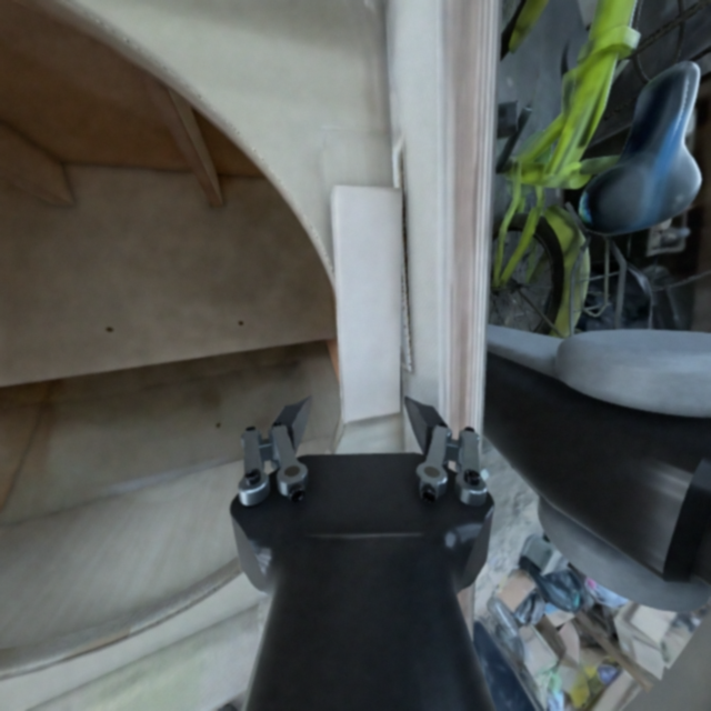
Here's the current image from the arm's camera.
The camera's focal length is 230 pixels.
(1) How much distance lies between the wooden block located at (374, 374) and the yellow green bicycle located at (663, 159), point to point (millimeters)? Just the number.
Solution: 691
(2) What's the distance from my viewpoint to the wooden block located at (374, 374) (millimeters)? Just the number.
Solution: 192
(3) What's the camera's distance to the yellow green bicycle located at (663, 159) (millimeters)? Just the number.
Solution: 416
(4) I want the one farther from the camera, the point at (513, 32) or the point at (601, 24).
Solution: point at (513, 32)
